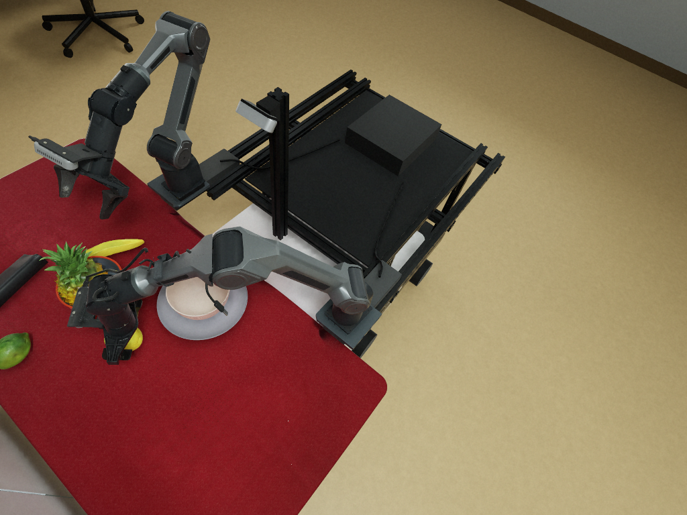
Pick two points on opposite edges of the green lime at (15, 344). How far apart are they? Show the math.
Actual size ≈ 6.9 cm
Endpoints: (15, 333), (15, 365)
Apparent size = 365 − 333 = 32 px
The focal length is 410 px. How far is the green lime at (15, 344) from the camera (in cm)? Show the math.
Depth = focal length × actual size ÷ apparent size = 410 × 6.9 ÷ 32 = 88.4 cm
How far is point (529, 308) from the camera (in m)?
2.05
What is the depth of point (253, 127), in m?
2.52
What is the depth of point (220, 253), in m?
0.69
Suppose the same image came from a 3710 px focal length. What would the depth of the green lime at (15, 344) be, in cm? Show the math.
Depth = focal length × actual size ÷ apparent size = 3710 × 6.9 ÷ 32 = 800.0 cm
